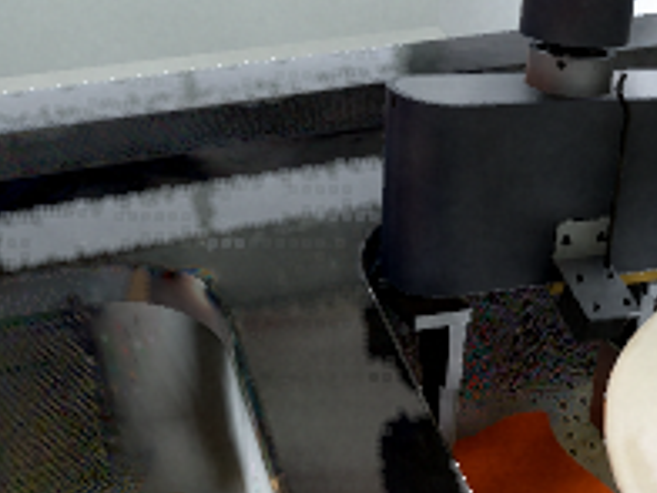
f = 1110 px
far object the surface at (149,390) vs the surface at (571,58) = the surface at (149,390)
lens-to-surface at (212,404) distance = 504 millimeters
front-most of the surface at (598,246), the surface at (554,394) = the surface at (598,246)
the surface at (551,471) depth value = 544 millimeters
the surface at (149,390) to the surface at (212,404) dist = 34 millimeters
the surface at (232,434) z-depth = 496 millimeters
